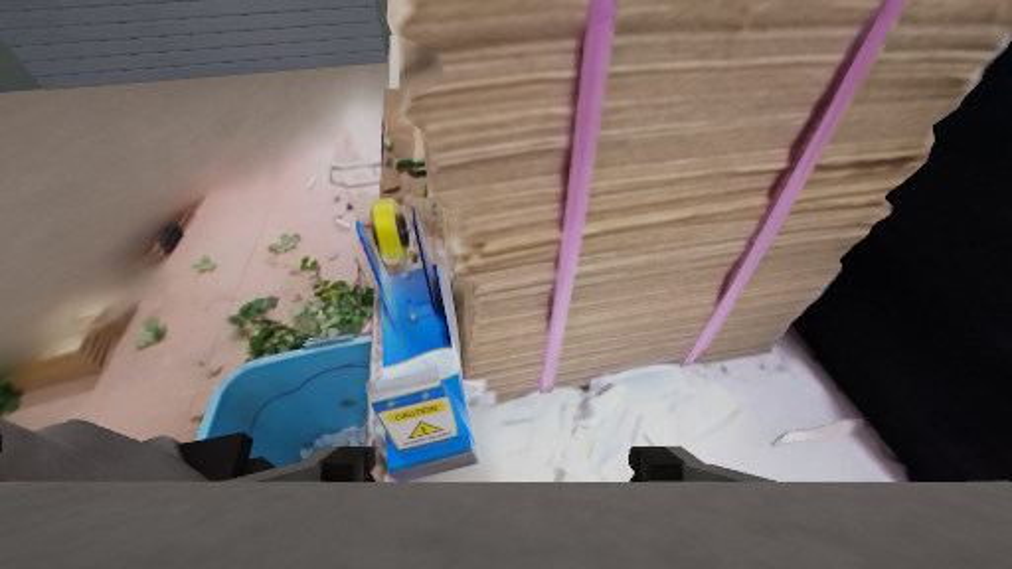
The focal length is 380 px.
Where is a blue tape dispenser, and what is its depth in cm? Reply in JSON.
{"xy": [423, 376], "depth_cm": 20.6}
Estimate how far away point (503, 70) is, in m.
0.150
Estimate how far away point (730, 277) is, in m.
0.269
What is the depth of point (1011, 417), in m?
0.216
